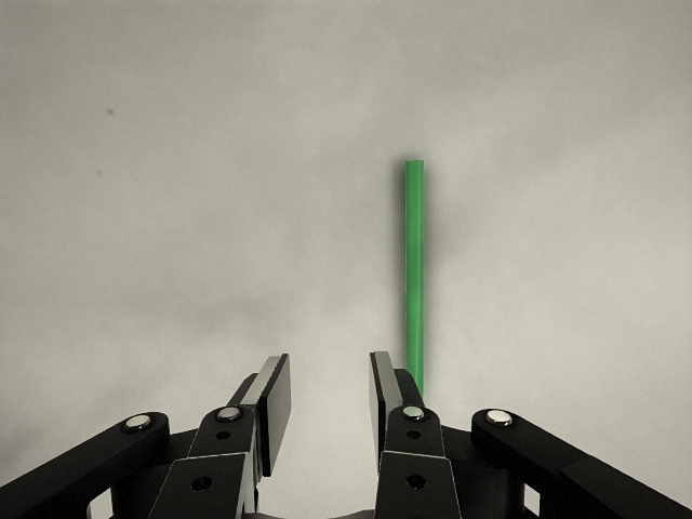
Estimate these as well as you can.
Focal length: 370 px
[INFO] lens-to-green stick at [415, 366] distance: 17.1 centimeters
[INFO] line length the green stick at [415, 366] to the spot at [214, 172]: 12.7 centimeters
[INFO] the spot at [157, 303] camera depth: 17.7 centimeters
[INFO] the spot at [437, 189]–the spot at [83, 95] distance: 16.2 centimeters
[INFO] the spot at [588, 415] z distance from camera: 18.2 centimeters
